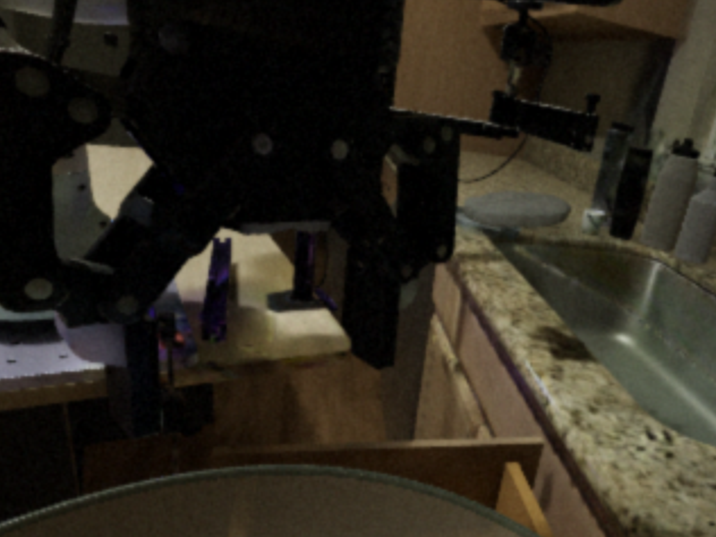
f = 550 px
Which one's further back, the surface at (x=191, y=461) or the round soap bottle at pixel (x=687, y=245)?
The surface at (x=191, y=461)

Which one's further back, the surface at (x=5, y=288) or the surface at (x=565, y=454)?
The surface at (x=565, y=454)

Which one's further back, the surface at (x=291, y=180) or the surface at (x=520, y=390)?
The surface at (x=520, y=390)

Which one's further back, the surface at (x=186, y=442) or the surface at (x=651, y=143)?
The surface at (x=186, y=442)

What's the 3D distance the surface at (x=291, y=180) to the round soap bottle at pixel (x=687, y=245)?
111.1 centimeters

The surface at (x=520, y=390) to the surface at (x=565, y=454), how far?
13.9 centimeters

